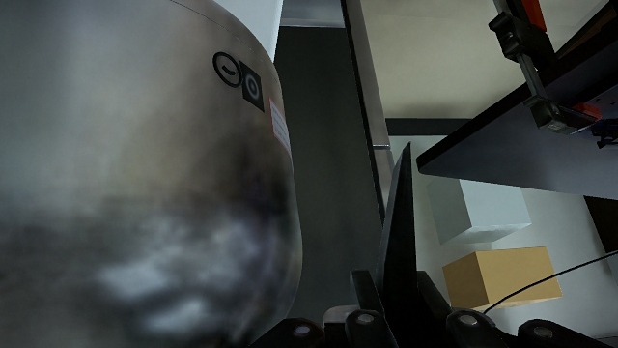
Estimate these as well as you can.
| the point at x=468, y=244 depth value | 1.88 meters |
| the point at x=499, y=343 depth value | 0.11 meters |
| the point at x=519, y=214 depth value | 1.62 meters |
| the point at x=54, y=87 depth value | 0.10 meters |
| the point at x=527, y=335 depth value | 0.11 meters |
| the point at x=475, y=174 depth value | 0.61 meters |
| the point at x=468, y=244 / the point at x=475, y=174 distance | 1.39 meters |
